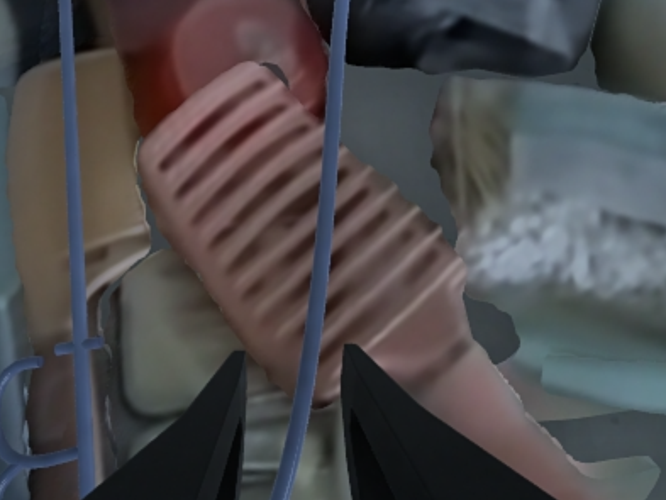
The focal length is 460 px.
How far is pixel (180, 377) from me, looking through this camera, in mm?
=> approximately 155 millimeters
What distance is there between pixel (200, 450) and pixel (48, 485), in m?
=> approximately 0.109 meters
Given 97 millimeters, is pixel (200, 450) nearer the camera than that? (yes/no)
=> yes
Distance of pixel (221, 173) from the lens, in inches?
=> approximately 6.4 inches
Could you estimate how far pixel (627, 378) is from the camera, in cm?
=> approximately 16.4 centimeters
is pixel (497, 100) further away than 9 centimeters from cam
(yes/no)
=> yes
